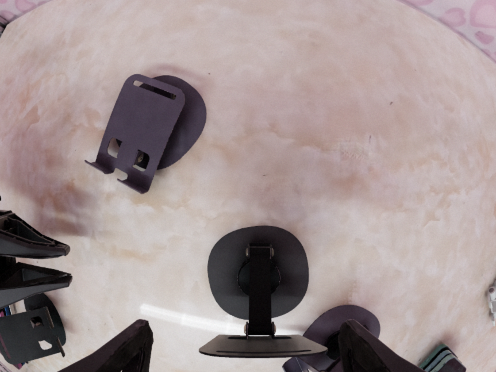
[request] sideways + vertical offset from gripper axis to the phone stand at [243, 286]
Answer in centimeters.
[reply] 0.1cm left / 3.9cm down
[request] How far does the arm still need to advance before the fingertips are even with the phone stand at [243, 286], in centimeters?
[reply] about 7.9cm
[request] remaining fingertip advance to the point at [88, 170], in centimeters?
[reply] about 12.3cm
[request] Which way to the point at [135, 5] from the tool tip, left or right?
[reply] left
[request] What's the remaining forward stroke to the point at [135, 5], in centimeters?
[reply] about 18.8cm
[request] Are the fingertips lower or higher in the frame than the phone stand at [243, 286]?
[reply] lower
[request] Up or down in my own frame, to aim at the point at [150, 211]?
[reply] up
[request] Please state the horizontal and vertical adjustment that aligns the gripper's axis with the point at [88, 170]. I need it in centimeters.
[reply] 15.1cm left / 5.0cm up
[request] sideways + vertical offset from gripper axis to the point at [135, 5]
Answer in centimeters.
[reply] 12.7cm left / 23.7cm up
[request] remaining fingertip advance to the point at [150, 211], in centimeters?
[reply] about 10.9cm
